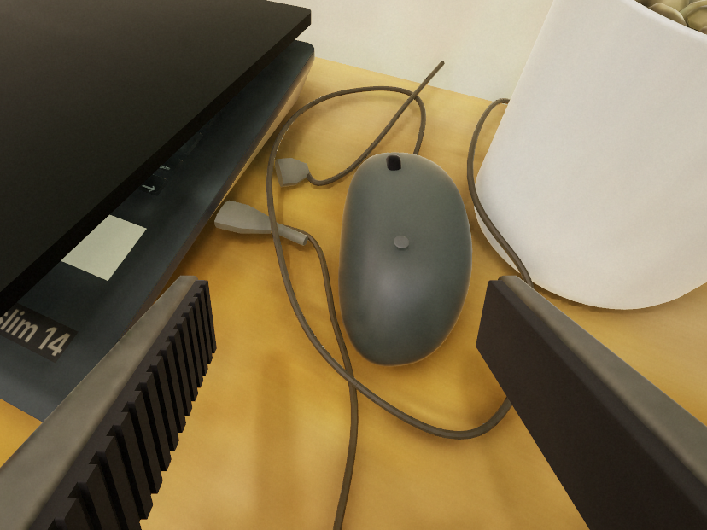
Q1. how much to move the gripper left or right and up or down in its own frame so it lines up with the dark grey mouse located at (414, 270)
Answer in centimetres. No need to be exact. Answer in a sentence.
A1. To center the dark grey mouse located at (414, 270) on the tool axis, the gripper moves 3 centimetres right and 1 centimetre down.

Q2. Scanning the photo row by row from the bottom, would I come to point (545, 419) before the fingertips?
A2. Yes.

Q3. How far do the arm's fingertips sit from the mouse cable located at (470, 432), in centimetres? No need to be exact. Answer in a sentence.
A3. The mouse cable located at (470, 432) lies roughly 8 centimetres from the fingertips.

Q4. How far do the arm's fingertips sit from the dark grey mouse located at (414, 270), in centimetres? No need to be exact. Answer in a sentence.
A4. The dark grey mouse located at (414, 270) lies roughly 5 centimetres from the fingertips.

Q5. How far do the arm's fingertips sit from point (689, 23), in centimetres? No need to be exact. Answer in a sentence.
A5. Point (689, 23) lies roughly 11 centimetres from the fingertips.

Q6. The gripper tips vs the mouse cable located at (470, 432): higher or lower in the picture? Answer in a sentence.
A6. The gripper tips are higher in the picture.

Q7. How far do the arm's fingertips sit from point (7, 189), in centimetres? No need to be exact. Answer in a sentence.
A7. Point (7, 189) lies roughly 11 centimetres from the fingertips.

